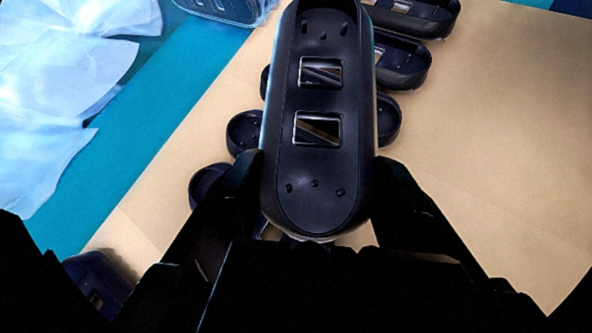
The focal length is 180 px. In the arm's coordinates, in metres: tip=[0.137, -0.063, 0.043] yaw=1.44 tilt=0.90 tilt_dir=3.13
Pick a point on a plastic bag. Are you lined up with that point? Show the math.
Plastic bag: pixel (86, 75)
Where the gripper would land if lowered vertically: (320, 176)
Gap right in the image ~ -0.324 m
Gap up in the image ~ 0.127 m
Image right, in the arm's axes = (cos(yaw), sin(yaw)) = (cos(1.44), sin(1.44)) = (0.130, 0.991)
Image up, in the arm's axes = (-sin(yaw), cos(yaw)) = (-0.991, 0.130)
Move = gap right * image right + gap up * image up = -0.324 * (0.130, 0.991) + 0.127 * (-0.991, 0.130) = (-0.168, -0.305) m
Target = tip + move = (0.137, -0.063) + (-0.168, -0.305) = (-0.031, -0.368) m
Length of the move = sqrt((-0.168)**2 + (-0.305)**2) = 0.348 m
Lined up (within 0.02 m)? 0.348 >= 0.02, so no
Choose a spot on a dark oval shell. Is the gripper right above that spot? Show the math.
Dark oval shell: pixel (407, 57)
Where the gripper would land if lowered vertically: (320, 176)
Gap right in the image ~ 0.082 m
Gap up in the image ~ 0.123 m
Image right, in the arm's axes = (cos(yaw), sin(yaw)) = (cos(1.44), sin(1.44)) = (0.130, 0.991)
Image up, in the arm's axes = (-sin(yaw), cos(yaw)) = (-0.991, 0.130)
Move = gap right * image right + gap up * image up = 0.082 * (0.130, 0.991) + 0.123 * (-0.991, 0.130) = (-0.111, 0.097) m
Target = tip + move = (0.137, -0.063) + (-0.111, 0.097) = (0.026, 0.034) m
Length of the move = sqrt((-0.111)**2 + 0.097**2) = 0.147 m
Lined up (within 0.02 m)? 0.147 >= 0.02, so no
